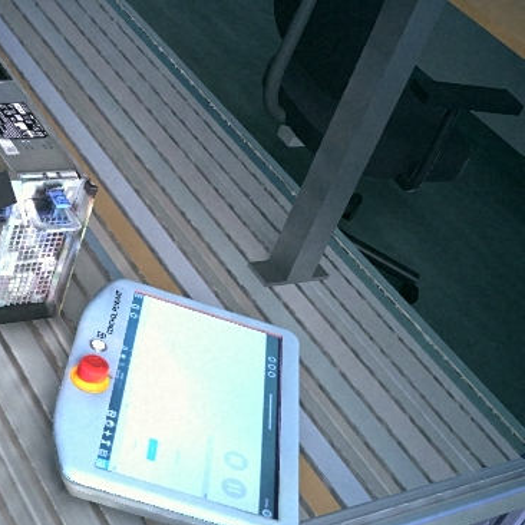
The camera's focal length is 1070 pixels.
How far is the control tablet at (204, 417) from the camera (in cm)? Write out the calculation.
Real size ≈ 23.1 cm
Edge pixels: (63, 377), (298, 445)
Size in the image = √((298 − 63)² + (445 − 377)²) = 245 px
Depth = focal length × real size ÷ size in the image = 1070 × 23.1 ÷ 245 = 100.9 cm
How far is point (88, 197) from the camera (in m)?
1.025
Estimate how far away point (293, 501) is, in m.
0.953
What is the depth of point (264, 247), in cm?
135.6
